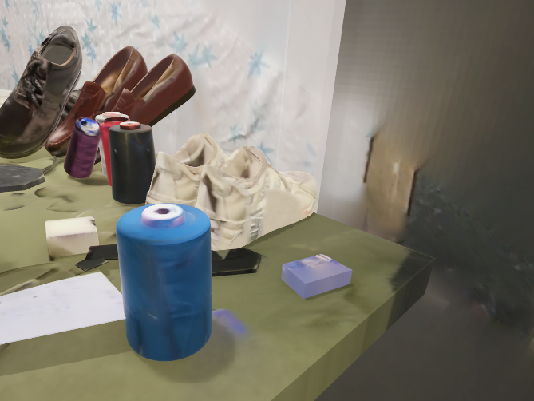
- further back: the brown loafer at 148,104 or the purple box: brown loafer
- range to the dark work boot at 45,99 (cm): 73.4
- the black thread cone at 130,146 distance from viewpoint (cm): 53.0
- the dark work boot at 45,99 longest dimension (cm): 28.1
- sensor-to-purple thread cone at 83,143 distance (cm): 60.0
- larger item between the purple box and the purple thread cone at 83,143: purple thread cone
